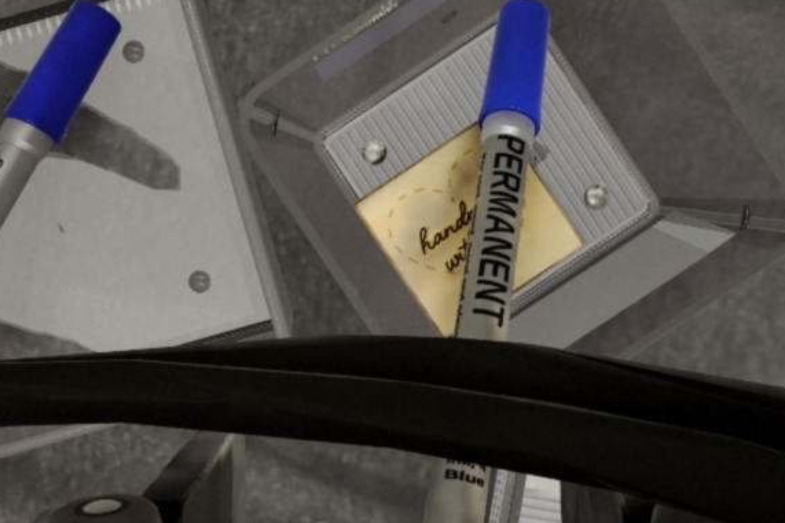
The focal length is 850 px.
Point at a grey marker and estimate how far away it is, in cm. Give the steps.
Pixel: (491, 266)
Edges: (471, 222), (519, 228)
Apparent size = √((519 - 471)² + (228 - 222)²) = 48 px
Actual size ≈ 1.2 cm
Distance = focal length · actual size / apparent size = 850 · 1.2 / 48 = 21.2 cm
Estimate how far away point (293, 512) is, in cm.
27.6
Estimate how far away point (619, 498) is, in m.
0.10
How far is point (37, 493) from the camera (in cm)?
27.2
